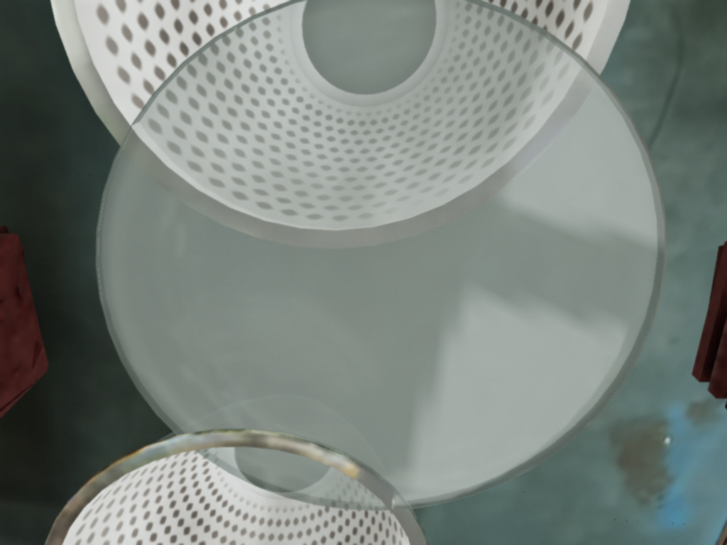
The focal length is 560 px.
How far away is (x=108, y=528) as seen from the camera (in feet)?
0.391

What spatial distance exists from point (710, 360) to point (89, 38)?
0.309 ft

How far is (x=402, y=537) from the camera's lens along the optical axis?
120 mm

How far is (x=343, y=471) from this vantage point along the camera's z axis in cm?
9.8

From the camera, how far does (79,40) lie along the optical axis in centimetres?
7.4

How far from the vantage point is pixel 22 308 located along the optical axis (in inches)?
2.97

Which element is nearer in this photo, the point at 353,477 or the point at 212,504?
the point at 353,477

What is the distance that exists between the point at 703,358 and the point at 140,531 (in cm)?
12.1

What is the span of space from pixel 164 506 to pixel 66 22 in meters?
0.109

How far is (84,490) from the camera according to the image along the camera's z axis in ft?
0.324

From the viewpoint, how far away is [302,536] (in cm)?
15.1

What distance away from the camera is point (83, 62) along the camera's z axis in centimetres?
7.5

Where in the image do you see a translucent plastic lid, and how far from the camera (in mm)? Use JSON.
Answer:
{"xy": [476, 223], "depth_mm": 82}

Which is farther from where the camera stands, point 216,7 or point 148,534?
point 148,534

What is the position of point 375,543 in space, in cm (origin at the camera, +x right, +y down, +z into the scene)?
(0.3, 6.4, 13.4)

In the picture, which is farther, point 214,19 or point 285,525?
point 285,525

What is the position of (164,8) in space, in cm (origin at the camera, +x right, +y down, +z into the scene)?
(-3.1, -4.1, 8.8)
